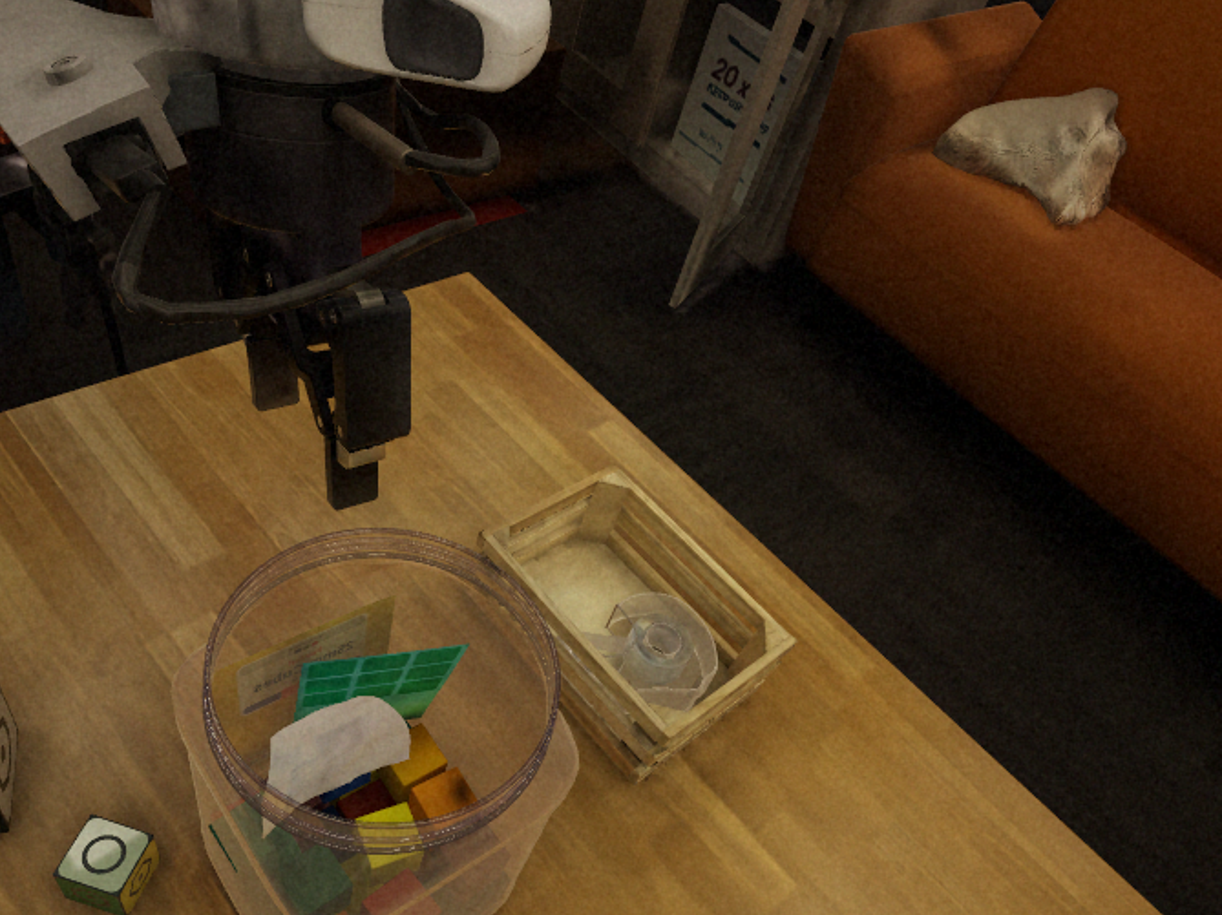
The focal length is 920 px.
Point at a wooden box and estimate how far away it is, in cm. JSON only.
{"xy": [570, 598], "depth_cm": 57.9}
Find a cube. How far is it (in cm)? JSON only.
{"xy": [112, 855], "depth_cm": 39.9}
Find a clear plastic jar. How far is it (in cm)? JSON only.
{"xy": [475, 645], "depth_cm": 38.5}
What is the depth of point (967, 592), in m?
1.74
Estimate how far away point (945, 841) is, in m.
0.54
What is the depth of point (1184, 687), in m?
1.73
